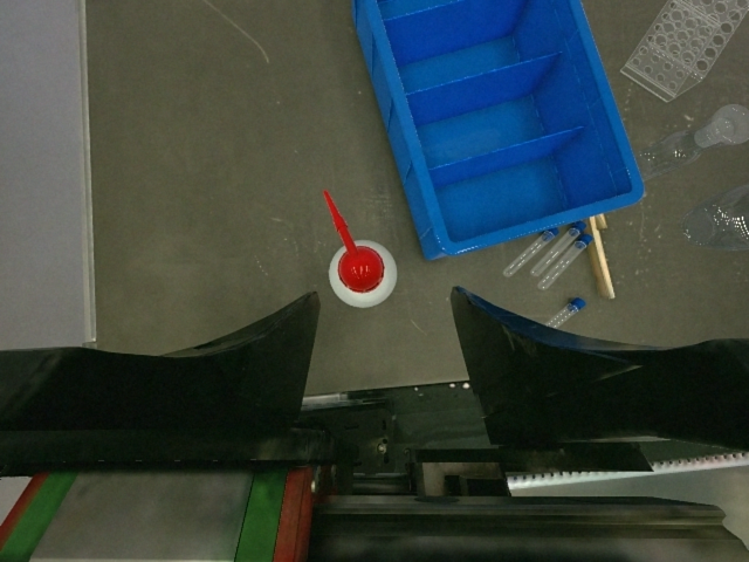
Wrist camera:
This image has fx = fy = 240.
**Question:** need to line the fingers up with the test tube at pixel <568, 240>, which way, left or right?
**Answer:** right

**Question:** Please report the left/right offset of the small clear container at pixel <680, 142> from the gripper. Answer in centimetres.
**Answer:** 32.4 cm right

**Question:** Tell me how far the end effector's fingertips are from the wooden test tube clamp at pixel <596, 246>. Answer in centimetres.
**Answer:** 31.1 cm

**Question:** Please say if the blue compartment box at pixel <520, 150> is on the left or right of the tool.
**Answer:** right

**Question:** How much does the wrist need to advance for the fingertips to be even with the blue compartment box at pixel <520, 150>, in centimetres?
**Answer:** 18.5 cm

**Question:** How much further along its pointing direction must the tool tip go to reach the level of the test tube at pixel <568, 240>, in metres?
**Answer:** 0.133 m

